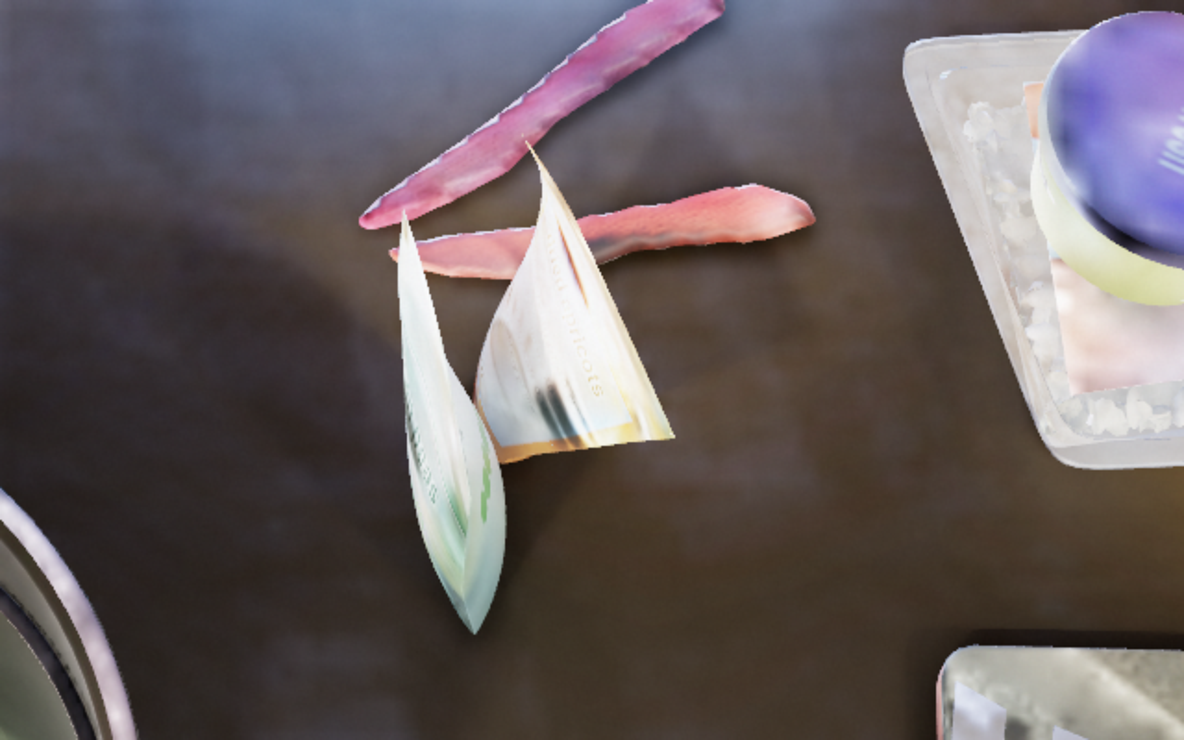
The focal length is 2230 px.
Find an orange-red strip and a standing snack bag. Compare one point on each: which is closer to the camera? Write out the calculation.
Orange-red strip: pixel (737, 221), depth ~ 90.1 cm
Standing snack bag: pixel (554, 380), depth ~ 76.8 cm
Comparison: 76.8 < 90.1
Answer: standing snack bag
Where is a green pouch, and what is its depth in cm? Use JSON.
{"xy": [448, 476], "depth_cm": 70.4}
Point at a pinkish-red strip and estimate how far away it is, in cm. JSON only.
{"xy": [574, 73], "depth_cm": 92.9}
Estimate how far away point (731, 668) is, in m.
0.844
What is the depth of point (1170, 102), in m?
0.785
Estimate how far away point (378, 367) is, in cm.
89.0
